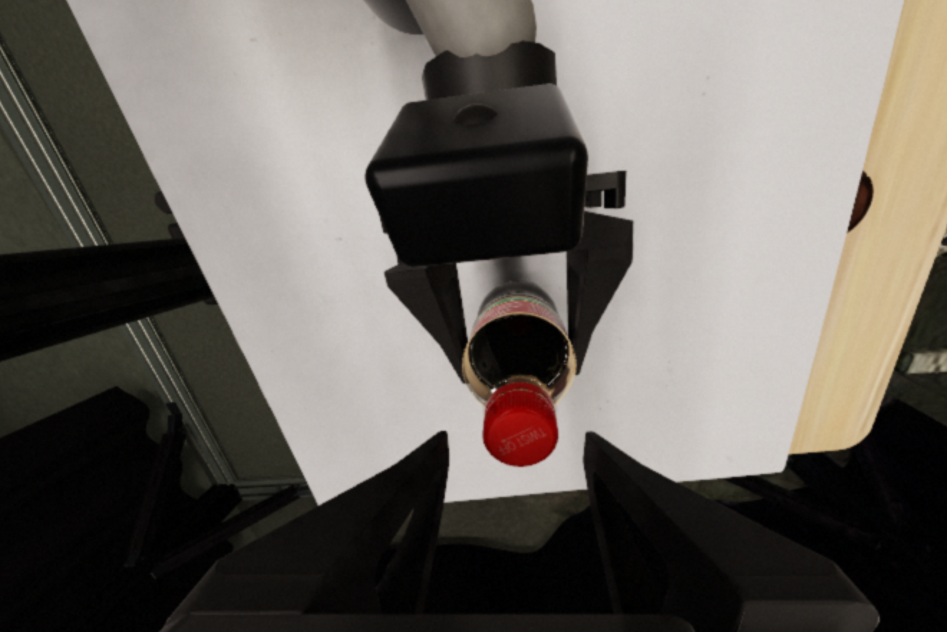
> Side of pixel (x=801, y=163) with respect to the end effector: left or right?
Right
> Side of pixel (x=689, y=40) with respect to the end effector: left or right?
Right
> distance from camera to pixel (x=801, y=163)? Use centimeters.
22.9 cm
> How far into the scene is pixel (x=689, y=40), counting from the camera? Use centimeters.
20.3 cm
